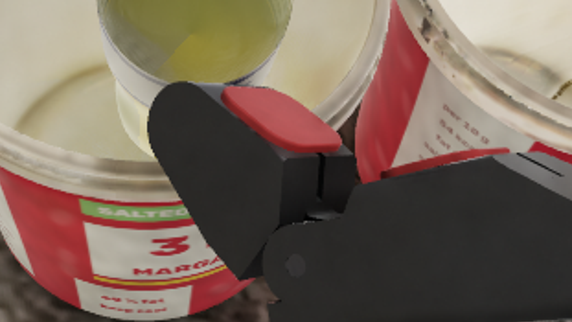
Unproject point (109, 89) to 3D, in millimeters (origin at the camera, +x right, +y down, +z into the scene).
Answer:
(-96, -39, 527)

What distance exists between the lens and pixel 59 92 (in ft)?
1.711

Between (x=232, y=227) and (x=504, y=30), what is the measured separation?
348 millimetres

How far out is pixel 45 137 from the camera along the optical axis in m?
0.507

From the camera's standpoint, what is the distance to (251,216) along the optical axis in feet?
0.830

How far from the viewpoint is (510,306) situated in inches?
8.31

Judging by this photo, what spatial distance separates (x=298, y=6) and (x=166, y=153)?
198 mm

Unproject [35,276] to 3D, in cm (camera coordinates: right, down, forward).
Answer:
(-11.9, 5.5, 46.3)

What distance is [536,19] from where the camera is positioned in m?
0.546

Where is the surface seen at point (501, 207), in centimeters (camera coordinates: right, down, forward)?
(4.8, 1.0, 21.2)

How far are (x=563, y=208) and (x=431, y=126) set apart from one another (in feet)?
0.702

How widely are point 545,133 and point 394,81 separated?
3.83 inches

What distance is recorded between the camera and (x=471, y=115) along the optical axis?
15.14 inches

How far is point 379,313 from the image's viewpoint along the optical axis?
0.754 ft

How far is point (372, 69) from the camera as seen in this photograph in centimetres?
35.5

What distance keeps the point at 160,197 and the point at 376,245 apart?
11.4 centimetres

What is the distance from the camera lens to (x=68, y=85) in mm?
525
